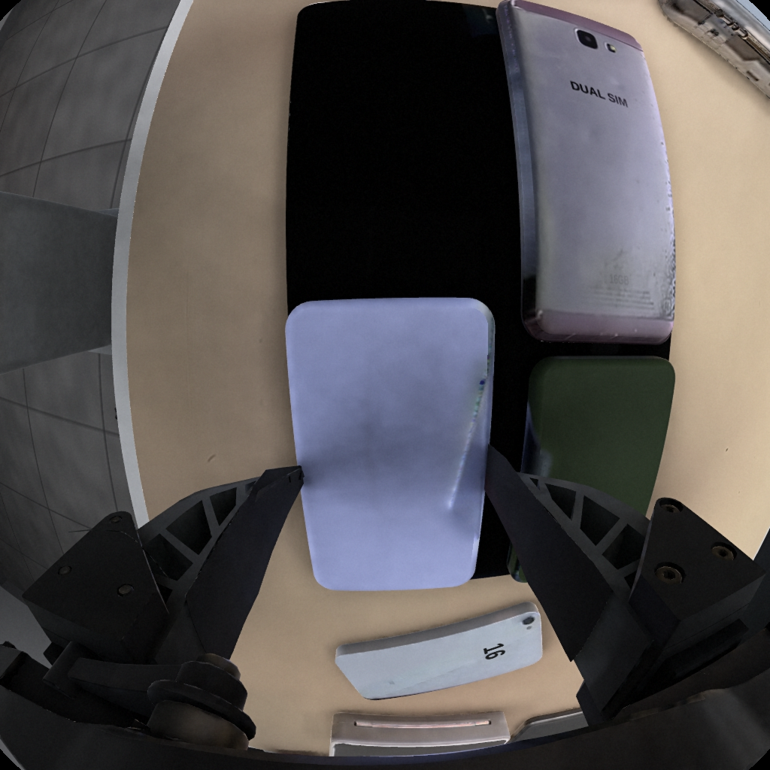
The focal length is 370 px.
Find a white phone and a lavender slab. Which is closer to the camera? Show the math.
White phone: pixel (453, 647), depth ≈ 15.4 cm
Lavender slab: pixel (373, 445), depth ≈ 11.7 cm
Comparison: 11.7 < 15.4
Answer: lavender slab
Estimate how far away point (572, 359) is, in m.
0.112
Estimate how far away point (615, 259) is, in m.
0.103
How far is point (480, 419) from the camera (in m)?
0.115
